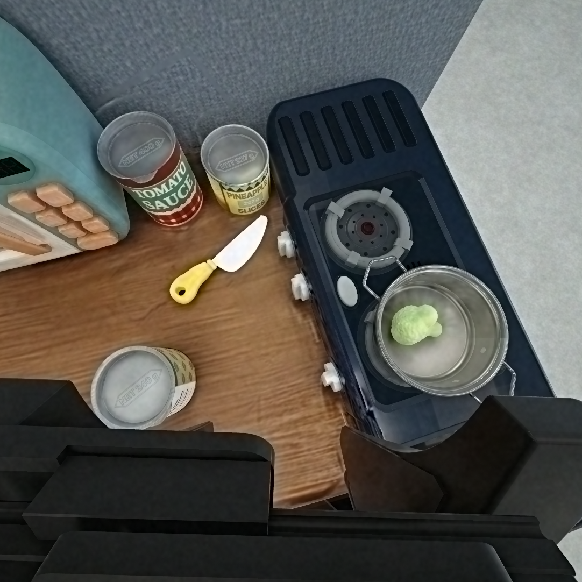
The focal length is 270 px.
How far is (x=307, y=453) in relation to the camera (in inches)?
9.86

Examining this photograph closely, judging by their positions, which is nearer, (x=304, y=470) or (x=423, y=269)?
(x=423, y=269)

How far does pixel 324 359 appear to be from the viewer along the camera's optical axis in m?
0.274

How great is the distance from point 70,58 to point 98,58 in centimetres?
2.0

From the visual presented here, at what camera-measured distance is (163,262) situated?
11.51 inches

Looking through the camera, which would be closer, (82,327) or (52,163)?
(52,163)

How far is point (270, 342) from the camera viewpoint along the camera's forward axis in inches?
10.84

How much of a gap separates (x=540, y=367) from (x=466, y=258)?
0.376 feet

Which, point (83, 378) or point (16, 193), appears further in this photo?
point (83, 378)

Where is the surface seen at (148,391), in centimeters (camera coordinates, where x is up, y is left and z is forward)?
(-8.4, 11.7, 21.3)

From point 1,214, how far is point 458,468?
316 mm

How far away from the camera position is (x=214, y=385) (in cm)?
26.2

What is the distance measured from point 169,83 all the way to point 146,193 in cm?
11.0

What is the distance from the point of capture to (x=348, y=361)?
23.3cm

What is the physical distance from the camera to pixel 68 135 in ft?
0.670

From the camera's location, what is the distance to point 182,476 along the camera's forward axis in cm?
3.4

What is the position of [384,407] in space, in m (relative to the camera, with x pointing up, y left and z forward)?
(-0.101, -0.079, 0.226)

